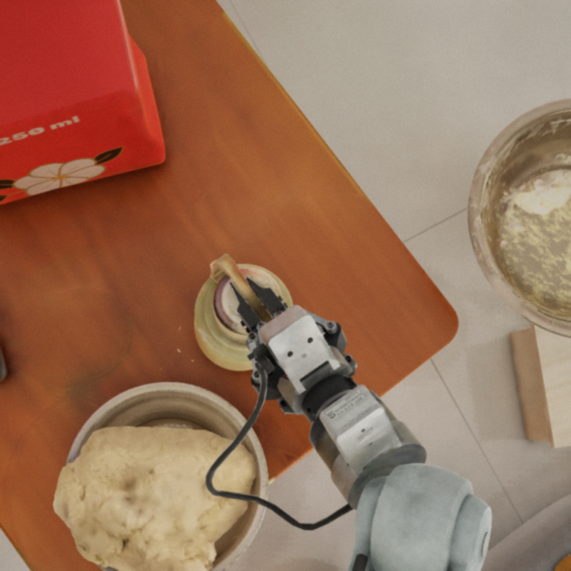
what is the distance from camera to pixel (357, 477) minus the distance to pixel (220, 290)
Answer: -202 millimeters.
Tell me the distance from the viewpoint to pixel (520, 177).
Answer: 1150 millimeters.
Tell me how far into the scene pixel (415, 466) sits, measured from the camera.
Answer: 756 millimeters.
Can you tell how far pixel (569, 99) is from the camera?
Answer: 1085 millimeters.
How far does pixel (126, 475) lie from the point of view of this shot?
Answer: 1015 millimeters.
